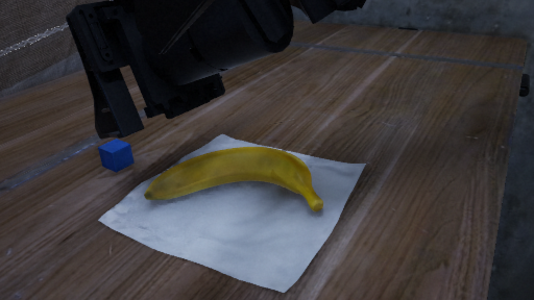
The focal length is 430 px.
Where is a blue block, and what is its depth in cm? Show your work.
Position in the image: (112, 154)
Edge pixels: (101, 159), (131, 152)
Apparent size = √((131 − 101)² + (159 − 152)²) = 31 px
Physical size ≈ 3.4 cm
Distance from the camera = focal length × physical size ÷ apparent size = 430 × 3.4 ÷ 31 = 47.2 cm
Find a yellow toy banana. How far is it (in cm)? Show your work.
Position in the image: (196, 168)
Edge pixels: (166, 170), (311, 180)
Apparent size = √((311 − 166)² + (180 − 170)²) = 145 px
Physical size ≈ 14.1 cm
Distance from the camera = focal length × physical size ÷ apparent size = 430 × 14.1 ÷ 145 = 41.8 cm
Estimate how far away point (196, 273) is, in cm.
34.4
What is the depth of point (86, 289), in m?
0.333
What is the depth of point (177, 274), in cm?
34.4
